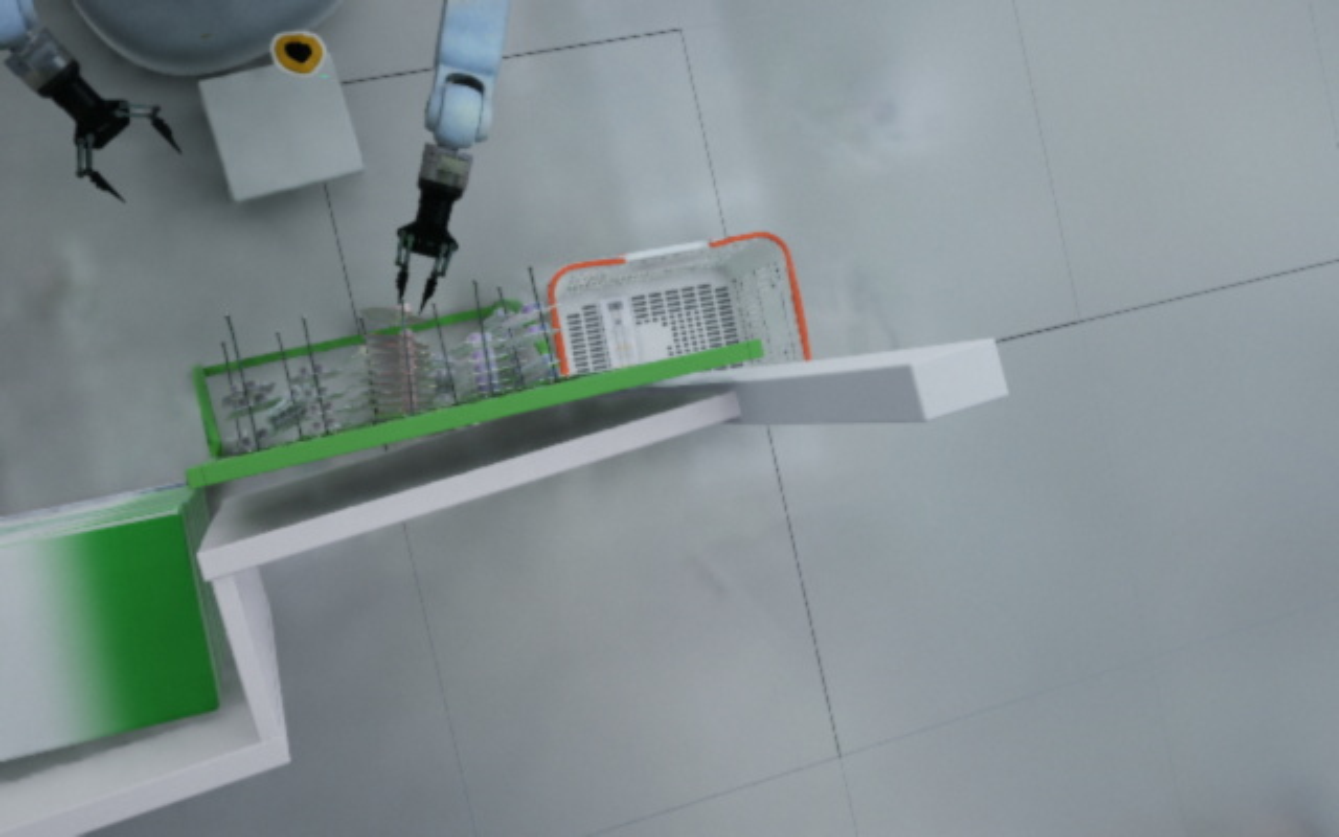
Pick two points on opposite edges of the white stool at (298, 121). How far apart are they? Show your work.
Physical span: about 24.6 cm
Endpoints: (215, 143), (346, 110)
Span in pixels = sqrt((346 - 215)^2 + (143 - 110)^2) = 135 px
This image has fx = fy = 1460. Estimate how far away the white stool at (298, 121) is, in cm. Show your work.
Depth = focal length * physical span / span in pixels = 1460 * 24.6 / 135 = 266.0 cm
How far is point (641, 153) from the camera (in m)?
3.090
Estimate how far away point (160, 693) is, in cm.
166.2
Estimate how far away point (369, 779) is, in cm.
291.5
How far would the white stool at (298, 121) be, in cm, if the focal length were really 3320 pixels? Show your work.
Depth = focal length * physical span / span in pixels = 3320 * 24.6 / 135 = 605.0 cm
